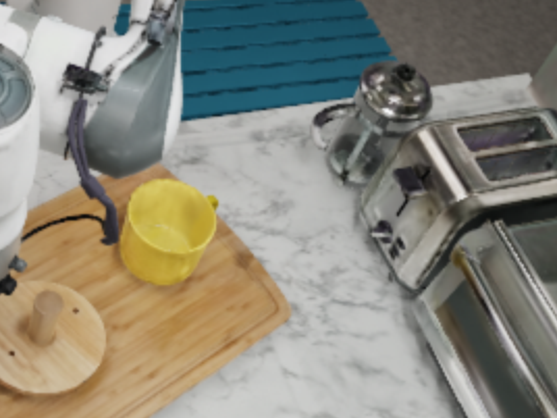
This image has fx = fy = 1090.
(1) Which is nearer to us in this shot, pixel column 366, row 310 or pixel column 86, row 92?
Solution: pixel column 86, row 92
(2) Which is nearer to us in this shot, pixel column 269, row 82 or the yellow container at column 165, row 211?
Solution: yellow container at column 165, row 211
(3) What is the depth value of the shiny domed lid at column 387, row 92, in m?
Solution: 1.42
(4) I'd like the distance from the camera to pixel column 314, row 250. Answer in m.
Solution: 1.46
